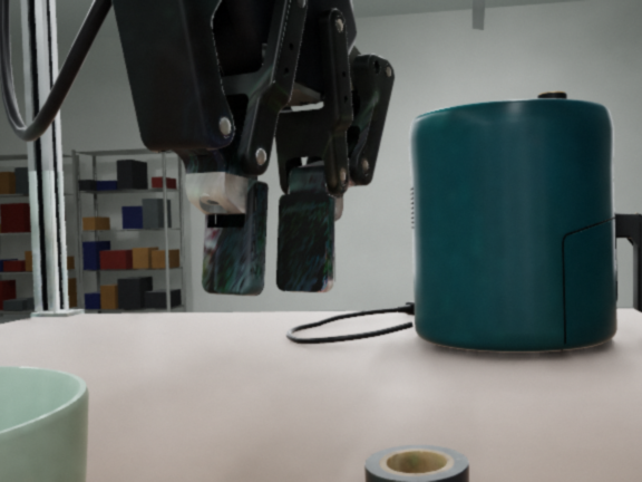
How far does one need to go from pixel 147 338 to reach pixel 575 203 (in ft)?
1.836

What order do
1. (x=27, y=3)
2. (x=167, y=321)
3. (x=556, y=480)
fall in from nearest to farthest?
(x=556, y=480)
(x=167, y=321)
(x=27, y=3)

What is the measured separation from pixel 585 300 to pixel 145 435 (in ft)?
1.449

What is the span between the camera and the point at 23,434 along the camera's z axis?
0.366 feet

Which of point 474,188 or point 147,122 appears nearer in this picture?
point 147,122

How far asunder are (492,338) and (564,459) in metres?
0.296

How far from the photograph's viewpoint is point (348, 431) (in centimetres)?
45.3

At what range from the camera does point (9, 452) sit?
109 mm

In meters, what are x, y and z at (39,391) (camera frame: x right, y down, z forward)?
(-0.064, 0.034, 0.159)

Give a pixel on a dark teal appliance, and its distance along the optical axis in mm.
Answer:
[513, 263], 663 mm

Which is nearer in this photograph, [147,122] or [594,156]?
[147,122]

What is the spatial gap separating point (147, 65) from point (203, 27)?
0.020 m

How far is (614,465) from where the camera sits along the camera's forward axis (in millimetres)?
365

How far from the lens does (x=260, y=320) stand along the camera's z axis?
1037 millimetres

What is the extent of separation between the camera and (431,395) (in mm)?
537

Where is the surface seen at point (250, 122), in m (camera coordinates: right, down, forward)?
(-0.022, -0.038, 0.218)

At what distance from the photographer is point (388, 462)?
0.343m

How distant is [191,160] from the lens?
0.714ft
